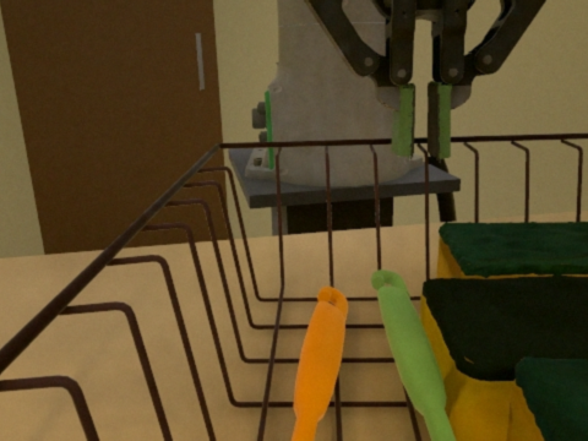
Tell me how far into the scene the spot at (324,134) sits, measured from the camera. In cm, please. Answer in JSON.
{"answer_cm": 50}
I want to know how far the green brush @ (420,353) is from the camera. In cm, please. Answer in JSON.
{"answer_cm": 20}
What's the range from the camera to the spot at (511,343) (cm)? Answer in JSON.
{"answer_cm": 18}
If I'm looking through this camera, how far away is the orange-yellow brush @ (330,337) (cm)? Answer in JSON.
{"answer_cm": 23}
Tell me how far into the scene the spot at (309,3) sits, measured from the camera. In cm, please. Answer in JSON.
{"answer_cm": 29}
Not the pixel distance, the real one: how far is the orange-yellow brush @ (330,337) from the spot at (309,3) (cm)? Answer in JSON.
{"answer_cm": 17}
